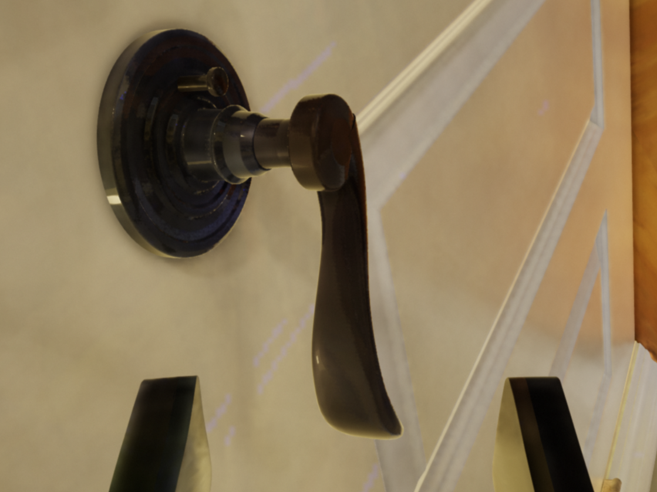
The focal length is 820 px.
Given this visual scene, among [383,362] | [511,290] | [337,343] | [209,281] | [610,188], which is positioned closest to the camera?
[337,343]

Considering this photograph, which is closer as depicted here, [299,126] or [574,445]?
[574,445]

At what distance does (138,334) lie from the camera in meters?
0.230

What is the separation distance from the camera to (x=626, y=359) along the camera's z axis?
1189mm

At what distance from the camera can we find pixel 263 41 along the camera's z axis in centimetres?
27.9

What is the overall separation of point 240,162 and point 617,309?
3.127 ft

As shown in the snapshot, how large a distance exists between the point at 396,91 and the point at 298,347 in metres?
0.154

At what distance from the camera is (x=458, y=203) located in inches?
18.47

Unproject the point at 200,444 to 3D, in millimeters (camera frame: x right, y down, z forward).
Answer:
(-17, 27, 110)

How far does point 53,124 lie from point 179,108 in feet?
0.128

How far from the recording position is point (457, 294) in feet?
1.565

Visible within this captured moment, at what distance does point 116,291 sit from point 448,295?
0.272 meters

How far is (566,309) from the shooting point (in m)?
0.768

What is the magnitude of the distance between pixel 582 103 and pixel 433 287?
418mm

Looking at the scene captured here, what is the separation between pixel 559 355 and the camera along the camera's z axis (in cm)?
78.3

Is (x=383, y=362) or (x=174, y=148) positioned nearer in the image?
(x=174, y=148)

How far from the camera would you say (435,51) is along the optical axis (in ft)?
1.465

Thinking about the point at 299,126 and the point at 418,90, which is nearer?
the point at 299,126

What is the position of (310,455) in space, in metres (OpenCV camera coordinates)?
(-0.007, 0.083, 0.325)

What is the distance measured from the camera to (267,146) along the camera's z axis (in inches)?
8.63

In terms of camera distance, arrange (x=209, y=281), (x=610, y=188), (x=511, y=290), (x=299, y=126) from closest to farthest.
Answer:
(x=299, y=126) → (x=209, y=281) → (x=511, y=290) → (x=610, y=188)

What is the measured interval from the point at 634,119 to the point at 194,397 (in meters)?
1.099

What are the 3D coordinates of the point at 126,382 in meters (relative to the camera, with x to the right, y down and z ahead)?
(-0.056, 0.037, 0.227)
